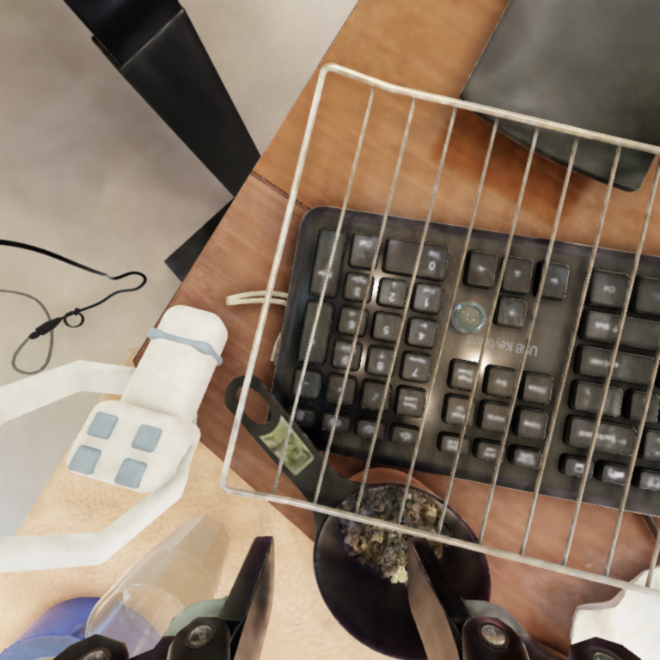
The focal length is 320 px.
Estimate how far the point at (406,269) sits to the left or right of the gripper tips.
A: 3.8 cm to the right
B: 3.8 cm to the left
A
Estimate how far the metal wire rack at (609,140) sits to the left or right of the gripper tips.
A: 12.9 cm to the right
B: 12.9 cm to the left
A
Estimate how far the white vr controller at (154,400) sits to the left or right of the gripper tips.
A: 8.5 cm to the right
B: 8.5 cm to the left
B
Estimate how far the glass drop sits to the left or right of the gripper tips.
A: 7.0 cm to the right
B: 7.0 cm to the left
A
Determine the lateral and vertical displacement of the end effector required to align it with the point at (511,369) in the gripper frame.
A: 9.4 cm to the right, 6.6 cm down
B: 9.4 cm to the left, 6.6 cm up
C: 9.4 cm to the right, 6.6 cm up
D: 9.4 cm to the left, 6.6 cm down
C
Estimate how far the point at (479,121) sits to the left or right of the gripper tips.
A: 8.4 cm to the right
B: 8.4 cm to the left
A
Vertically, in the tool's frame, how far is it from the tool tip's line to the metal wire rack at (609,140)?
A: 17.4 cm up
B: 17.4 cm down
A
